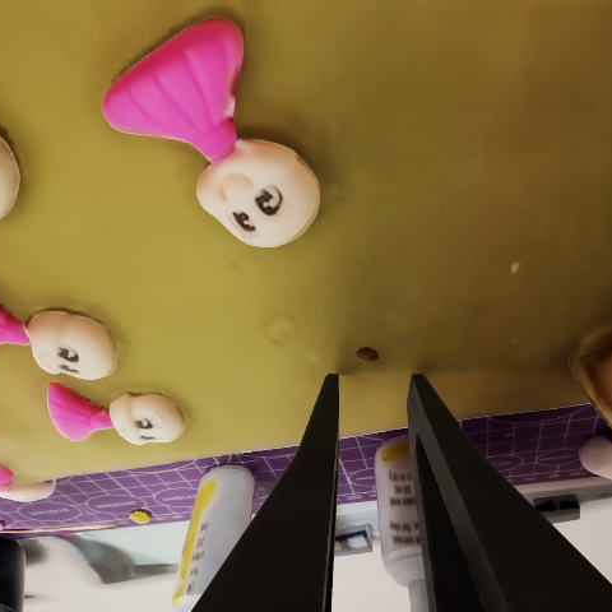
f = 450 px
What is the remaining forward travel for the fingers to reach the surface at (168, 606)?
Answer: ~2.6 cm
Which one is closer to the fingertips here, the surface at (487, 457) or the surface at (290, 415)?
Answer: the surface at (290, 415)
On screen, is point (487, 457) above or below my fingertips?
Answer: below
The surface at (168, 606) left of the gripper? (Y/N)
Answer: Y
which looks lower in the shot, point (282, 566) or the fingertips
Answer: point (282, 566)
